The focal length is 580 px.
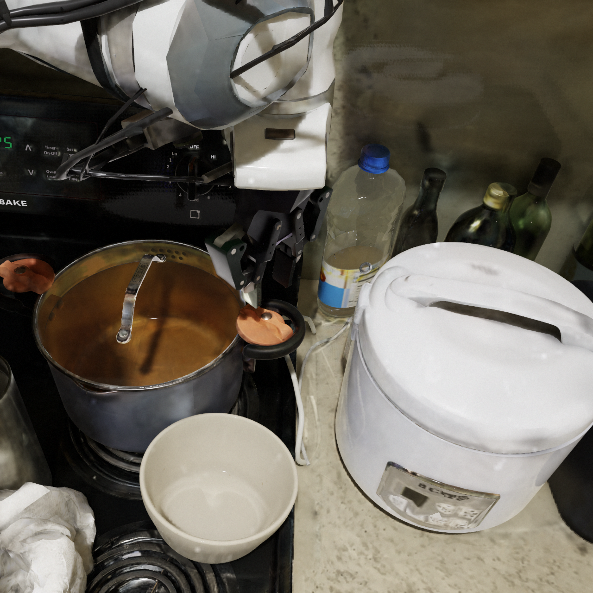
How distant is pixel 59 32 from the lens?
328 millimetres

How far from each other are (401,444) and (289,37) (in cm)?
39.7

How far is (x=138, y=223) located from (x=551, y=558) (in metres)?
0.65

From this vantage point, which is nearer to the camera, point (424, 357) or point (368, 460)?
point (424, 357)

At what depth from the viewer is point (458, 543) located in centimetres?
67.7

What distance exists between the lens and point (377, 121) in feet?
2.54

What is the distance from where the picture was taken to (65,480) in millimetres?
645

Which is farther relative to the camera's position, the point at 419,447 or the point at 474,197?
the point at 474,197

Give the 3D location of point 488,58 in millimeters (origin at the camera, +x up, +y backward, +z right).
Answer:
(293, -717, 236)

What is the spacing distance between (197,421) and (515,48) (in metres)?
0.58

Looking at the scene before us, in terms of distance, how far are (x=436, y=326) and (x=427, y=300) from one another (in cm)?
2.9

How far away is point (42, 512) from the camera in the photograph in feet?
1.82

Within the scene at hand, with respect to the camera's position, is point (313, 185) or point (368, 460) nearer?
point (313, 185)

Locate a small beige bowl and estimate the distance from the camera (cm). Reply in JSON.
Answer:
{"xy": [233, 470], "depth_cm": 65.2}

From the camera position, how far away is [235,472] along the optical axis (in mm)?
652

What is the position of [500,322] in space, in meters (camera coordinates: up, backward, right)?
(-0.027, -0.605, 0.212)

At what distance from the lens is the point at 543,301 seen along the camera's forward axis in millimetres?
579

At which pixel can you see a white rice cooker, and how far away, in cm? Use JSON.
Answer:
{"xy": [437, 438], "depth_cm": 53.7}

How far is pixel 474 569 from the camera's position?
0.66 m
